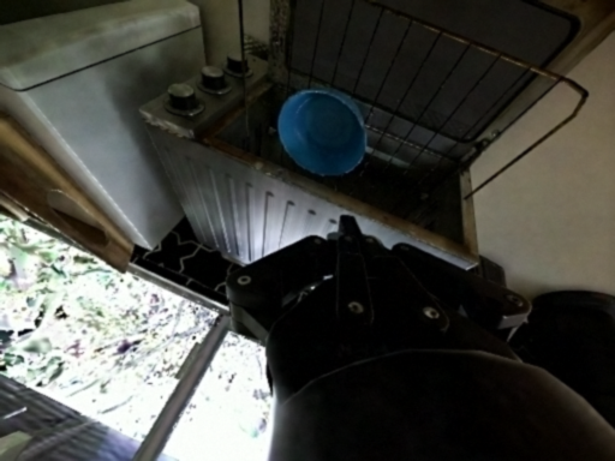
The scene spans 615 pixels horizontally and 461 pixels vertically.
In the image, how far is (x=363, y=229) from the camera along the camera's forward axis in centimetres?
25.9

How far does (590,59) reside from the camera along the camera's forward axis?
263 mm

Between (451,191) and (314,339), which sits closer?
(314,339)

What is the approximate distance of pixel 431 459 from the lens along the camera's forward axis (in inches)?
1.09

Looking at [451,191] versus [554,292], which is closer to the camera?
[451,191]

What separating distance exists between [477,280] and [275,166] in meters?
0.215

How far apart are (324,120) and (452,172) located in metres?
0.225

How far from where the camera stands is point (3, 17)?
0.213 m

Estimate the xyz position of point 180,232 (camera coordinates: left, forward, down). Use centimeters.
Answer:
(37.5, 64.2, 0.5)

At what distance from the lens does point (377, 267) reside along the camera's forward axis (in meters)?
0.100

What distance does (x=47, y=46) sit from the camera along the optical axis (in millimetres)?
214

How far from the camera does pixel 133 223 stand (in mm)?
423

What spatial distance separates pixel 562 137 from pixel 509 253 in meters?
0.301

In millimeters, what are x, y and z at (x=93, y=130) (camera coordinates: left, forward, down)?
(280, 283, -131)

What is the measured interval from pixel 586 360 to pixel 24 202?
1.046m

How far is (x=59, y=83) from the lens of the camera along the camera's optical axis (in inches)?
9.16

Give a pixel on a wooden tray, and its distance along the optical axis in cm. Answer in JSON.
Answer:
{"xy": [36, 174], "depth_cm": 27.7}

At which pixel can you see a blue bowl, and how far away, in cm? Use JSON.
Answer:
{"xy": [320, 117], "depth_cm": 28.8}

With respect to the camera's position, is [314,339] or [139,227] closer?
[314,339]
